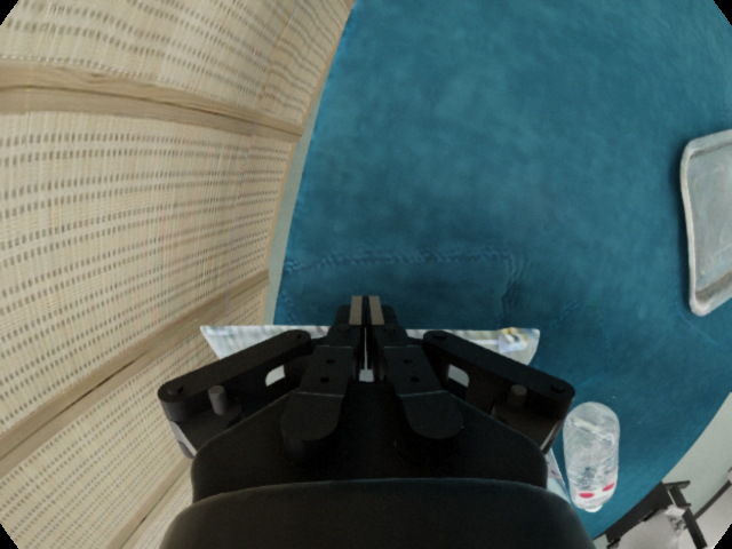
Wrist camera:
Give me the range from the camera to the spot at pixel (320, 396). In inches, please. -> In this image, the depth of the spot at pixel (320, 396) is roughly 2.6 inches.
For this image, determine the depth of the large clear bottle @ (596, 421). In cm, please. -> The depth of the large clear bottle @ (596, 421) is 22.5 centimeters.
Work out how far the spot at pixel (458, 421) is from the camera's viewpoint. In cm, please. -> In this image, the depth of the spot at pixel (458, 421) is roughly 5.7 centimeters.
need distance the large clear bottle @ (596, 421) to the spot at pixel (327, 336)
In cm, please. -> The Euclidean distance from the large clear bottle @ (596, 421) to the spot at pixel (327, 336) measures 30.5 centimeters.
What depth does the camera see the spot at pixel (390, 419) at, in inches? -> From the lens, the spot at pixel (390, 419) is about 2.7 inches away.
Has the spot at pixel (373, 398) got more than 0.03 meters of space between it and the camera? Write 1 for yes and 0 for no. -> 1
